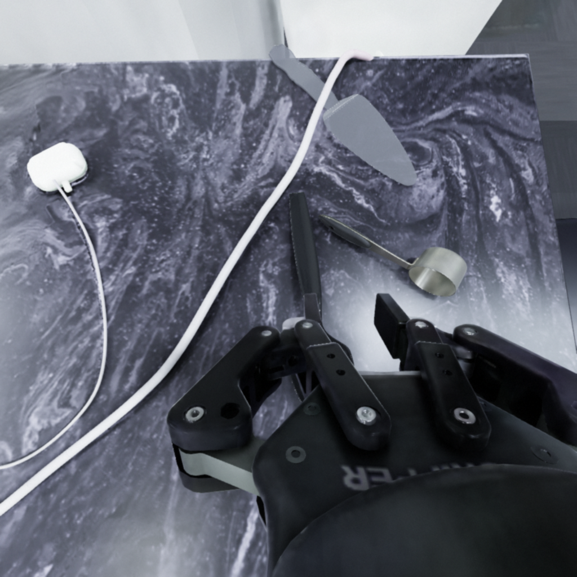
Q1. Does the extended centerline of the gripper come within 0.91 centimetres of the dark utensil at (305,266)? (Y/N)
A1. N

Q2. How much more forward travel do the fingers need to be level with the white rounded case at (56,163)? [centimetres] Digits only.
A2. 16.9

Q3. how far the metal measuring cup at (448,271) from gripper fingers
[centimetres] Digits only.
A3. 11.8

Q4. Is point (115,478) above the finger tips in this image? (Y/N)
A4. N

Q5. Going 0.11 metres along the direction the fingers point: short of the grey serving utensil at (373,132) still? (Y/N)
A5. Y

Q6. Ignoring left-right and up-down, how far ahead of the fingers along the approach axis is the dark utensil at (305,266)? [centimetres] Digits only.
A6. 9.7

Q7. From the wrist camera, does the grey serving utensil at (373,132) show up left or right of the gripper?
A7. right

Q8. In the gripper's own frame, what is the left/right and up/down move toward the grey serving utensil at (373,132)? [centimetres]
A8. right by 5.6; up by 11.9

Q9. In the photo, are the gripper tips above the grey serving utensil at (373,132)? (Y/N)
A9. N

